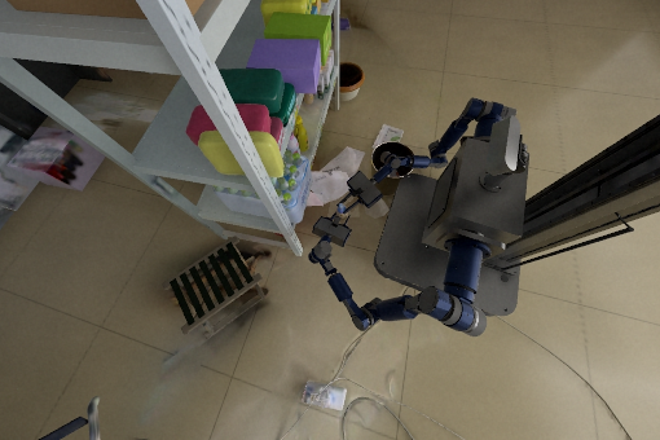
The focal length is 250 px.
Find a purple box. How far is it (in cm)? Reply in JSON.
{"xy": [293, 67], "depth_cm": 81.9}
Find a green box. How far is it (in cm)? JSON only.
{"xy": [309, 22], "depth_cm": 89.6}
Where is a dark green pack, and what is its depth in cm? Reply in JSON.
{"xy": [285, 115], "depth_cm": 80.9}
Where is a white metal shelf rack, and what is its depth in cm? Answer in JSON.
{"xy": [167, 149], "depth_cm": 83.5}
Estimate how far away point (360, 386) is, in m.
1.176
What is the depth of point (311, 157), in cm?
129.4
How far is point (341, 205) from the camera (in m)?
1.097
